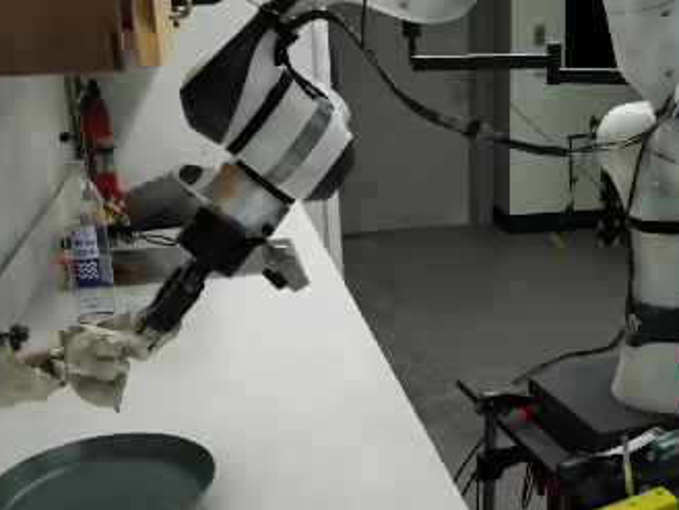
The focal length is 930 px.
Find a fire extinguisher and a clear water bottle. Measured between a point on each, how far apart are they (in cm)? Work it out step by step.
Fire extinguisher: pixel (100, 147), depth ≈ 254.6 cm
Clear water bottle: pixel (83, 215), depth ≈ 162.6 cm
Gap in the image plane ≈ 43.1 cm
Depth gap = 254.6 - 162.6 = 92.0 cm
Total distance = √(gap in the image plane² + depth gap²) = √(43.1² + 92.0²) = 101.6 cm
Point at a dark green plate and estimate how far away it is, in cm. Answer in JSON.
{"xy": [67, 490], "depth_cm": 110.1}
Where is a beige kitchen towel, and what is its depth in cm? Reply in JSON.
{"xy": [54, 356], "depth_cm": 96.5}
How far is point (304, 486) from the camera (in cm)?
111.9
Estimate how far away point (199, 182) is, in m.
1.019
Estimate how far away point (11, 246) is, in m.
1.810
